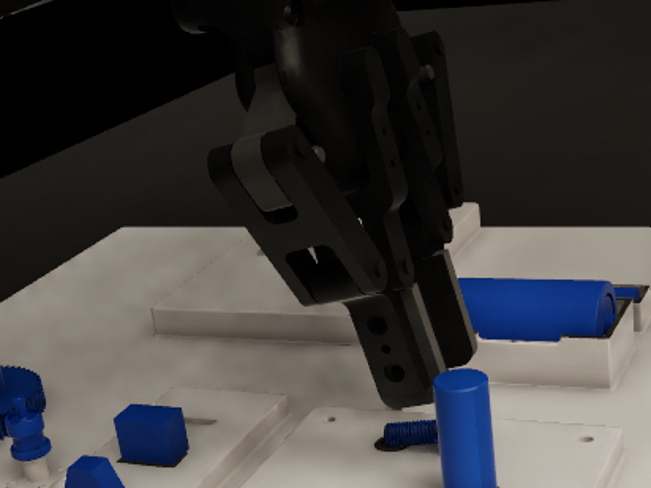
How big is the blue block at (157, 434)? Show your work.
True size: about 2.4 cm
Edge pixels: (116, 434), (186, 434)
Size in pixels = 186 - 116 = 70 px
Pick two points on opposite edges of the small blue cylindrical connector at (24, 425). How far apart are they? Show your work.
True size: about 2.3 cm
Edge pixels: (17, 394), (33, 459)
Size in pixels = sqrt((33 - 17)^2 + (459 - 394)^2) = 67 px
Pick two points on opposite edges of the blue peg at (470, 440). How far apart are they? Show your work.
True size: about 1.5 cm
Edge pixels: (439, 443), (492, 439)
Size in pixels = sqrt((492 - 439)^2 + (443 - 439)^2) = 53 px
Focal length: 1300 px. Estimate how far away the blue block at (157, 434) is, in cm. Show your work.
Distance = focal length * true size / size in pixels = 1300 * 2.4 / 70 = 44.6 cm
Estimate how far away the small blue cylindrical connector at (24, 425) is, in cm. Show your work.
Distance = focal length * true size / size in pixels = 1300 * 2.3 / 67 = 44.6 cm
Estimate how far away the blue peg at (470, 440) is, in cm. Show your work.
Distance = focal length * true size / size in pixels = 1300 * 1.5 / 53 = 36.8 cm
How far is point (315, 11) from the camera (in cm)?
35.4
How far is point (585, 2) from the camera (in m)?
1.243
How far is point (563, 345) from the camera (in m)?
0.463
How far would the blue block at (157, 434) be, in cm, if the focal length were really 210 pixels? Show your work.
Distance = focal length * true size / size in pixels = 210 * 2.4 / 70 = 7.2 cm
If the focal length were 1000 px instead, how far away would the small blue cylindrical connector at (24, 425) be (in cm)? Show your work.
Distance = focal length * true size / size in pixels = 1000 * 2.3 / 67 = 34.3 cm
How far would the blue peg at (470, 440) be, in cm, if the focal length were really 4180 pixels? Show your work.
Distance = focal length * true size / size in pixels = 4180 * 1.5 / 53 = 118.3 cm
